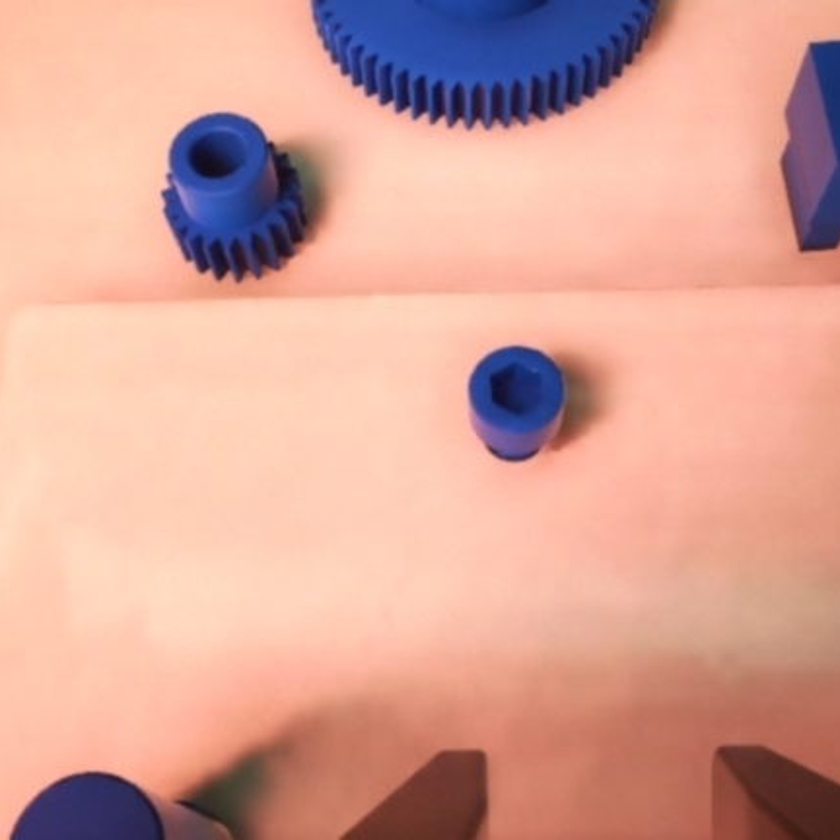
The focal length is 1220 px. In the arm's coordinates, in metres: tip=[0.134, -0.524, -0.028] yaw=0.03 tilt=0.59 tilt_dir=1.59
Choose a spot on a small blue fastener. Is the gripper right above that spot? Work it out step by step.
Small blue fastener: at (514, 428)
Going straight down, the gripper lands: below the picture
Gap right in the picture ~ -0.004 m
Gap up in the picture ~ 0.050 m
Picture right, in the arm's axes = (cos(yaw), sin(yaw)) = (cos(0.03), sin(0.03)) = (1.000, 0.030)
Picture up, in the arm's axes = (-sin(yaw), cos(yaw)) = (-0.030, 1.000)
Move = gap right * picture right + gap up * picture up = -0.004 * (1.000, 0.030) + 0.050 * (-0.030, 1.000) = (-0.005, 0.050) m
New position = tip + move = (0.134, -0.524) + (-0.005, 0.050) = (0.129, -0.474) m
Distance to move = sqrt((-0.005)**2 + 0.050**2) = 0.050 m
Lined up (within 0.02 m)? 0.050 >= 0.02, so no
